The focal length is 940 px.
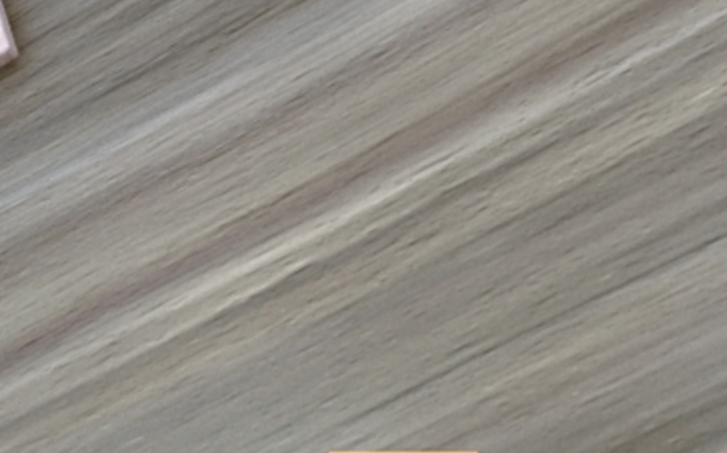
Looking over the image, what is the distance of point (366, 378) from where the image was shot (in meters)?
0.243

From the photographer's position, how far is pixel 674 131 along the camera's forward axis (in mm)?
247

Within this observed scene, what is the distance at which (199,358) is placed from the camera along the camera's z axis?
0.256m

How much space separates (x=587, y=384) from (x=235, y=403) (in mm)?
90

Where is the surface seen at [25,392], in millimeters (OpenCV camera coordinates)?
(-97, 48, 265)

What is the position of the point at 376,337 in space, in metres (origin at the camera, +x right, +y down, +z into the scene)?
(0.003, 0.029, 0.246)

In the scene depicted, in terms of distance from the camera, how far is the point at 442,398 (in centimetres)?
23.7

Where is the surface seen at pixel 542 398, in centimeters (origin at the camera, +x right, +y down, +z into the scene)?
(4.3, 4.2, 23.1)

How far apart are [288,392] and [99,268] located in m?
0.072

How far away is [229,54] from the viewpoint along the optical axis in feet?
0.951

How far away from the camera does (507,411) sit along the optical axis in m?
0.232

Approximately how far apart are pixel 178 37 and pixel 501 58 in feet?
0.336

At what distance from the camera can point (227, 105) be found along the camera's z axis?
0.283 m

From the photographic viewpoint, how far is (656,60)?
25.6cm

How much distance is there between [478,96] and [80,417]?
0.142m

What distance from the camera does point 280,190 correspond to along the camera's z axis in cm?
26.9
